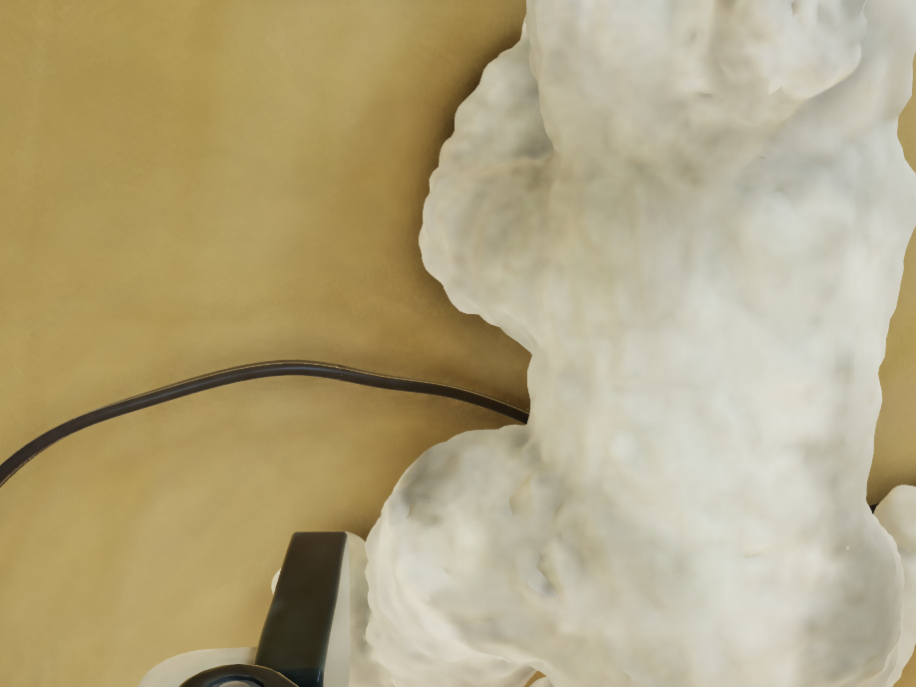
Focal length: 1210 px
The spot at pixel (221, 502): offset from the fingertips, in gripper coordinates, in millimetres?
The fingertips will meet the spot at pixel (221, 502) after a gripper-frame move of 81 millimetres left, 31 millimetres down and 100 millimetres forward.
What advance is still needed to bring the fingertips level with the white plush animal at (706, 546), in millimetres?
The white plush animal at (706, 546) is 23 millimetres ahead.
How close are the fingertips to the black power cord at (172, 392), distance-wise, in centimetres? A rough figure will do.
My estimate: 11 centimetres.
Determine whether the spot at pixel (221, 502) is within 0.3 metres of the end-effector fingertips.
yes
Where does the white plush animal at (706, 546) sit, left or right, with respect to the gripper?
Going by the photo, right.
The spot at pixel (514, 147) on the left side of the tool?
yes
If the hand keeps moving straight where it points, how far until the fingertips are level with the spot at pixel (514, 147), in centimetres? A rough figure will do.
About 8 centimetres, forward only.
